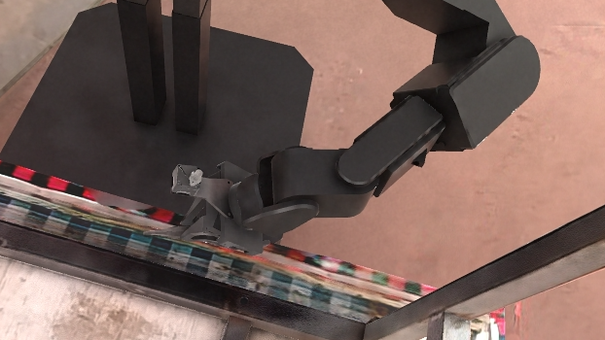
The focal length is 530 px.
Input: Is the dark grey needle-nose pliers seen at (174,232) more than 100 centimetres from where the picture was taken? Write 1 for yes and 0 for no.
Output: 0
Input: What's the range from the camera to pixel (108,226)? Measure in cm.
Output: Around 72.0 centimetres.
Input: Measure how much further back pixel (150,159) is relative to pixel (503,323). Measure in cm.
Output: Pixel (150,159) is farther by 37.7 centimetres.
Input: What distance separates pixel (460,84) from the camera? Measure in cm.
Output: About 59.3 centimetres from the camera.
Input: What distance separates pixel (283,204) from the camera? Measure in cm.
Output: Roughly 55.5 centimetres from the viewpoint.
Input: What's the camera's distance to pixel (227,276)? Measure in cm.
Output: Its depth is about 71.9 centimetres.
